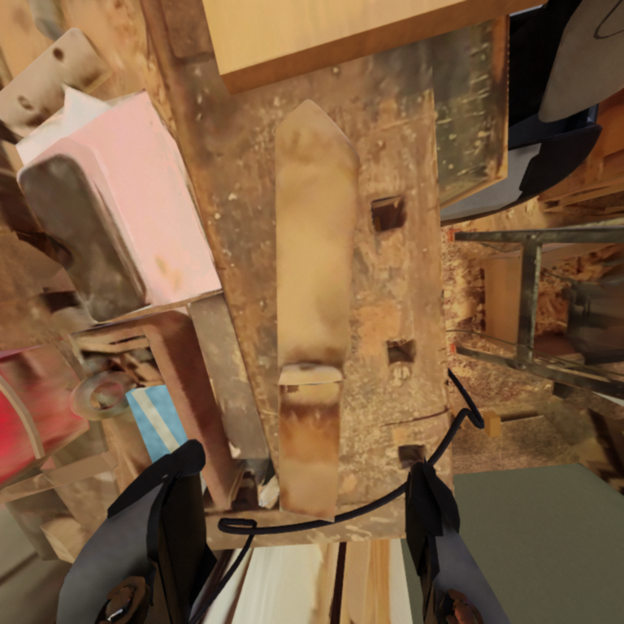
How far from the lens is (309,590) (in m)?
0.334

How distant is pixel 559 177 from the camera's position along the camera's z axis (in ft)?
2.028

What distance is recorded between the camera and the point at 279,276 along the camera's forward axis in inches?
6.10

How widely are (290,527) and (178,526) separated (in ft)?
0.863

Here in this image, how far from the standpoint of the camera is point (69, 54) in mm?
191

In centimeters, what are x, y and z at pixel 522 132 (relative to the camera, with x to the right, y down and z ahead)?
(72.3, -61.9, 67.9)

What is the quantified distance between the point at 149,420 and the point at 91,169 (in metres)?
0.290

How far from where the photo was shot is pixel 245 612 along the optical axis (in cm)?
32.7

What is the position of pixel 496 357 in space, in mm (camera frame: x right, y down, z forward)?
(800, 195, 854)

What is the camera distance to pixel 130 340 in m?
0.258

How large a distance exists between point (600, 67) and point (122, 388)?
939 millimetres

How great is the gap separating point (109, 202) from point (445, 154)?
1.126 ft

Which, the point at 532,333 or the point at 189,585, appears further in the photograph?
the point at 532,333

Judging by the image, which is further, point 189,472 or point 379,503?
point 379,503

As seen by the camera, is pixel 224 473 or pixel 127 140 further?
pixel 224 473

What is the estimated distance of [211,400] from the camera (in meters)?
0.287

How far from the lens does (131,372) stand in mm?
268
